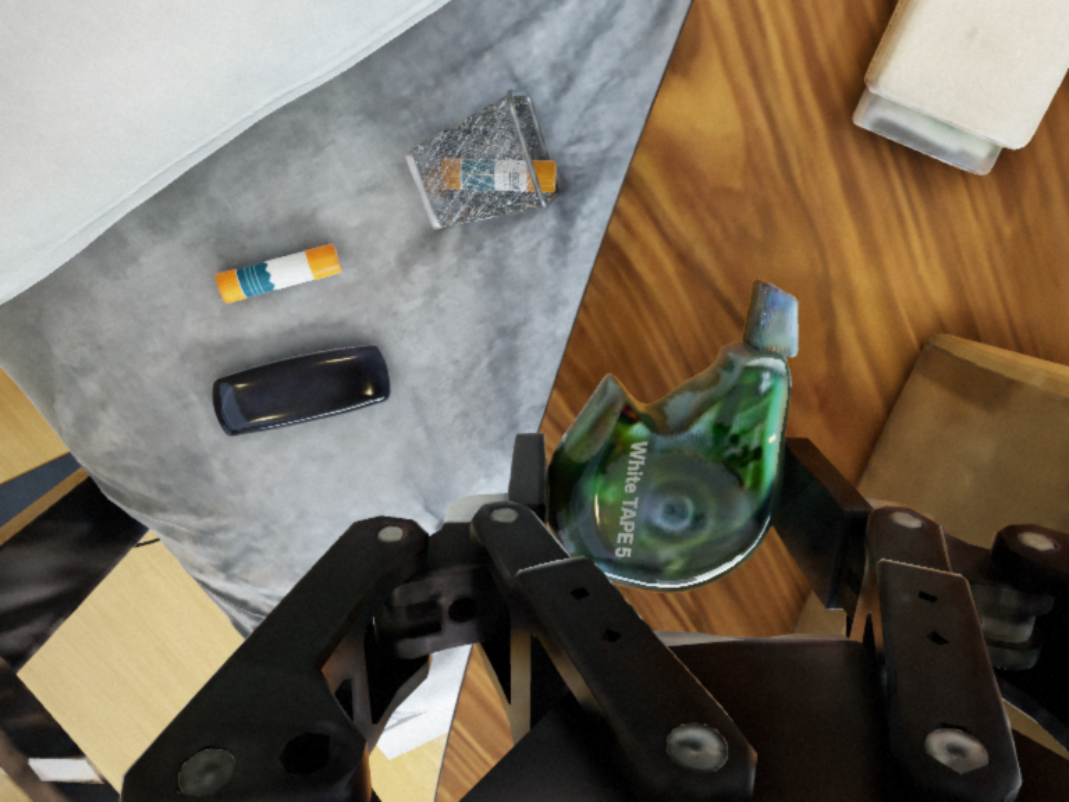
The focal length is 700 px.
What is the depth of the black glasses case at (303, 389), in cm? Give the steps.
Physical span ≈ 16.1 cm
Opposite edges: (214, 409), (389, 370)
Span in the image = sqrt((389 - 214)^2 + (409 - 370)^2) = 179 px
Depth = focal length * physical span / span in the image = 700 * 16.1 / 179 = 63.0 cm
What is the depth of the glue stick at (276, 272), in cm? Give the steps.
Physical span ≈ 7.8 cm
Opposite edges: (218, 289), (308, 264)
Span in the image = sqrt((308 - 218)^2 + (289 - 264)^2) = 93 px
Depth = focal length * physical span / span in the image = 700 * 7.8 / 93 = 58.7 cm
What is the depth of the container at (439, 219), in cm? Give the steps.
Physical span ≈ 9.1 cm
Opposite edges: (465, 118), (495, 215)
Span in the image = sqrt((495 - 465)^2 + (215 - 118)^2) = 102 px
Depth = focal length * physical span / span in the image = 700 * 9.1 / 102 = 62.5 cm
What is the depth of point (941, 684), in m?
0.08
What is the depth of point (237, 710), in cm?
7.8
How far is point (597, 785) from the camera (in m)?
0.07
